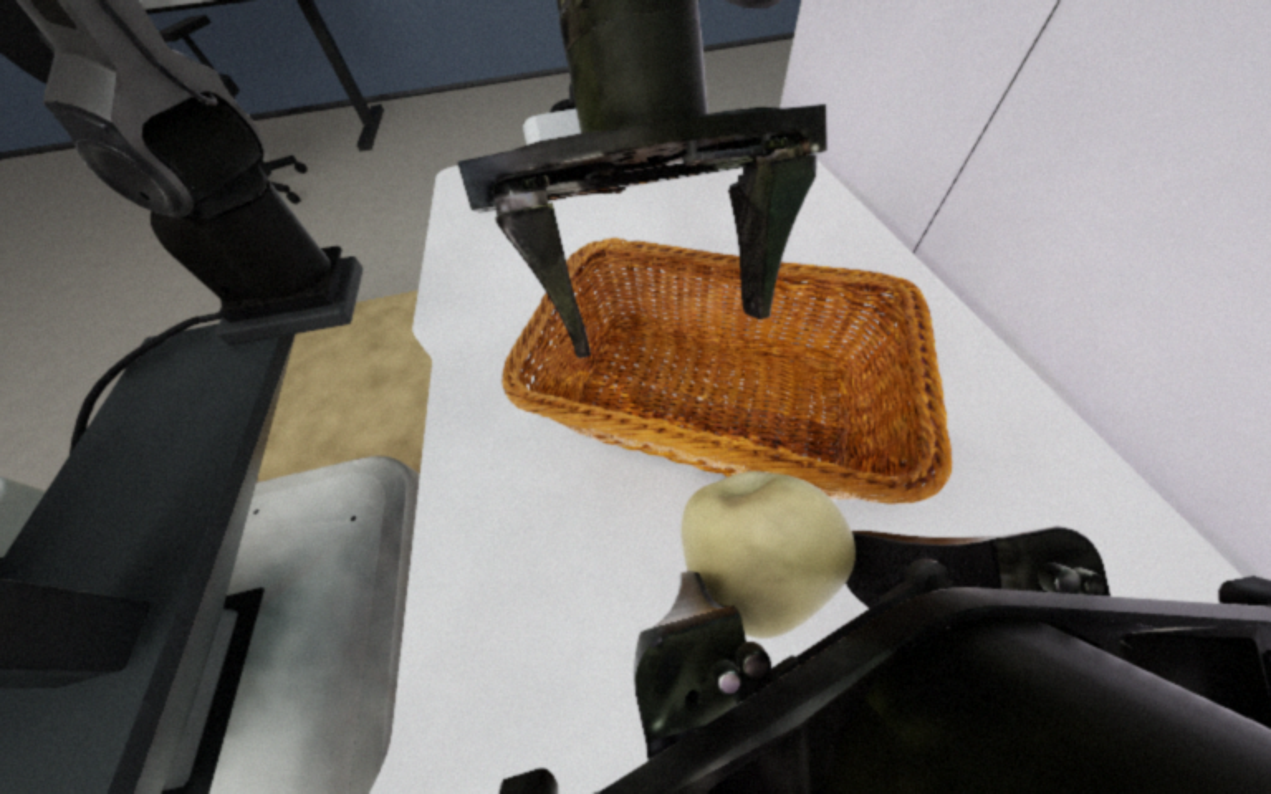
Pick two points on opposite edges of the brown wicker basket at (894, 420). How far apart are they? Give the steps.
Real span ≈ 29.2 cm
Edges: (516, 340), (944, 397)
Apparent span = √((944 - 516)² + (397 - 340)²) = 432 px
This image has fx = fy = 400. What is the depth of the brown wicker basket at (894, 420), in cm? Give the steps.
Depth = focal length × real span / apparent span = 400 × 29.2 / 432 = 27.0 cm
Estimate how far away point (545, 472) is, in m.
0.345
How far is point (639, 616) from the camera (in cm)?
27.8
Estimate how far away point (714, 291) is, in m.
0.366
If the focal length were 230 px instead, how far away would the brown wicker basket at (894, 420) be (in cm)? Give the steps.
Depth = focal length × real span / apparent span = 230 × 29.2 / 432 = 15.5 cm
